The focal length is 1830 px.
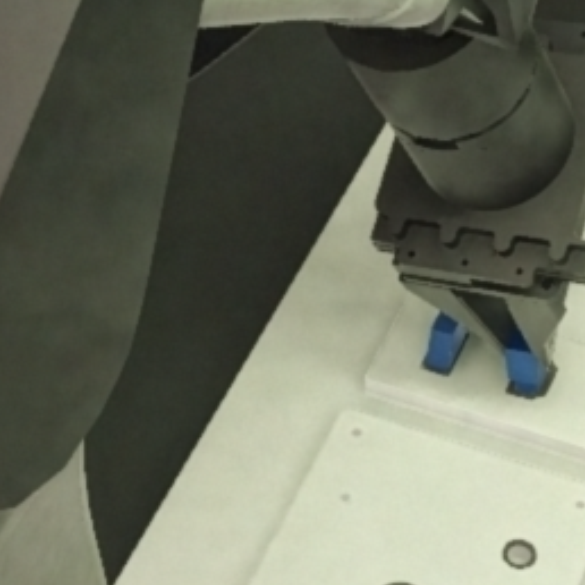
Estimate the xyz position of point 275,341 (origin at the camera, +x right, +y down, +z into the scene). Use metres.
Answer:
(-0.007, 0.020, 0.751)

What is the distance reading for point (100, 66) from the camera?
0.269 meters

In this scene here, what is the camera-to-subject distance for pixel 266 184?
2.689ft

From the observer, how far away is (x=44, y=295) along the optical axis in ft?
0.898

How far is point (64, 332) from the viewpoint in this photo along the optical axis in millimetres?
284

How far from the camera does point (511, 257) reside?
24.67 inches

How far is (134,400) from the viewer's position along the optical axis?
2.438ft

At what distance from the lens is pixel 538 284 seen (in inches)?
24.89

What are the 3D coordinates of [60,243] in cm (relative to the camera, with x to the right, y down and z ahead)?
(-3.4, -0.7, 27.4)

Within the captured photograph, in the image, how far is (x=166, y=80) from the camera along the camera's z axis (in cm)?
29.2

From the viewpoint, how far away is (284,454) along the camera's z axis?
713 millimetres
